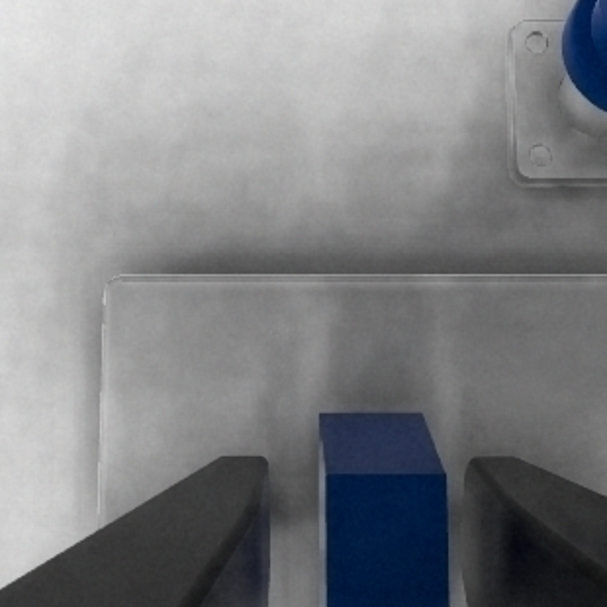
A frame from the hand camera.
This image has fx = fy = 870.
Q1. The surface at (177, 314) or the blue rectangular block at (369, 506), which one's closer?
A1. That would be the blue rectangular block at (369, 506).

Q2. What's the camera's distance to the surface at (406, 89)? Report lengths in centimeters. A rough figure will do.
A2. Roughly 10 centimeters.

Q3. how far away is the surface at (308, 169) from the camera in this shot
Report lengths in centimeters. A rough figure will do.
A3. Close to 9 centimeters.

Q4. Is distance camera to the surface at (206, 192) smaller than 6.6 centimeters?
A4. no

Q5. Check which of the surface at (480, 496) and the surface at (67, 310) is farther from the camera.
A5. I'd go with the surface at (67, 310).

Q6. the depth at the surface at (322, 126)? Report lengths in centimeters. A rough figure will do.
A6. Roughly 9 centimeters from the viewpoint.

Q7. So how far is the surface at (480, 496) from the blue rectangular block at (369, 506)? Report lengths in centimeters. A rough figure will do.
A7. About 1 centimeter apart.

